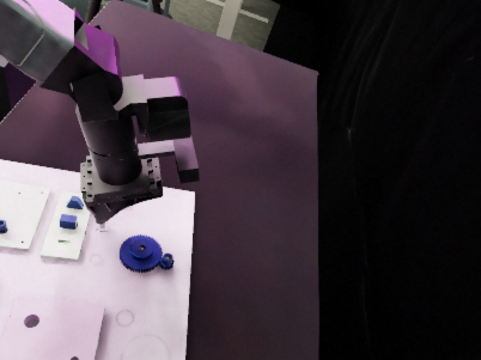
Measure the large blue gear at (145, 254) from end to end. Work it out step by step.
Actual span ≈ 6.1 cm
Endpoints: (119, 254), (162, 254)
Apparent span = 162 - 119 = 43 px
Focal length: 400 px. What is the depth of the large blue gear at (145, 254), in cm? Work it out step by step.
Depth = focal length × actual span / apparent span = 400 × 6.1 / 43 = 56.7 cm
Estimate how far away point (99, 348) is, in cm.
50.4
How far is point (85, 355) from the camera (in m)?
0.481
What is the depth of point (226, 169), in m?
0.789
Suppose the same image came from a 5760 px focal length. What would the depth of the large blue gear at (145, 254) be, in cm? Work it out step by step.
Depth = focal length × actual span / apparent span = 5760 × 6.1 / 43 = 817.1 cm
